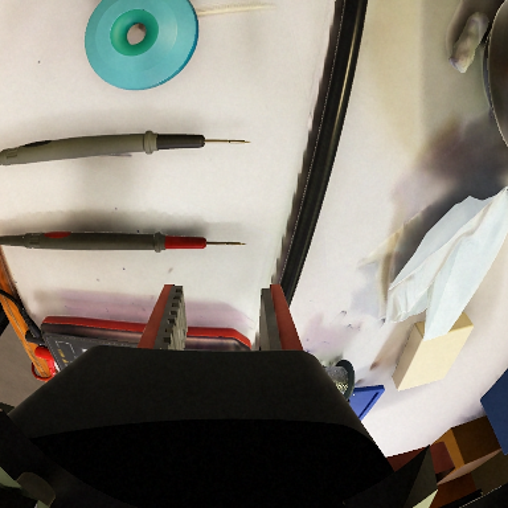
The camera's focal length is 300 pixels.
Query: hmm, the red-accented multimeter probe at (44, 241)... left of my hand or right?
Result: Left.
Query: hmm, the teal desoldering braid spool at (159, 40)... left of my hand or right?
Result: Left.
Query: hmm, the long black rod at (341, 77)... left of my hand or right?
Result: Right.
Query: hmm, the grey-green multimeter probe at (73, 146)... left of my hand or right?
Result: Left.
Query: hmm, the white tissue paper at (455, 238)... left of my hand or right?
Result: Right.
Query: hmm, the spot at pixel (455, 115)... left of my hand or right?
Result: Right.
